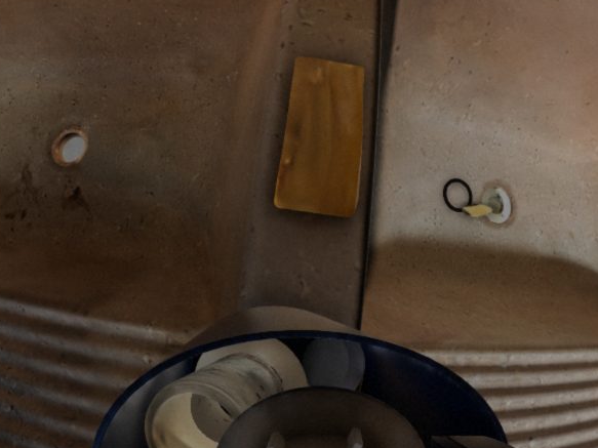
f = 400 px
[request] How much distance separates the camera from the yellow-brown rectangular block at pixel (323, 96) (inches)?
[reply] 8.9 in
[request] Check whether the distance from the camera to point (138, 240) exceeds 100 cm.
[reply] no
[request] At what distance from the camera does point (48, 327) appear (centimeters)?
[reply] 28.5 cm
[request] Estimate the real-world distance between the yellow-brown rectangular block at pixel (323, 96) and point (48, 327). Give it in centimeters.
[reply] 28.7 cm
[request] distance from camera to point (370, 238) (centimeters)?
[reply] 47.0 cm
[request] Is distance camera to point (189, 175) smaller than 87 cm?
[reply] yes
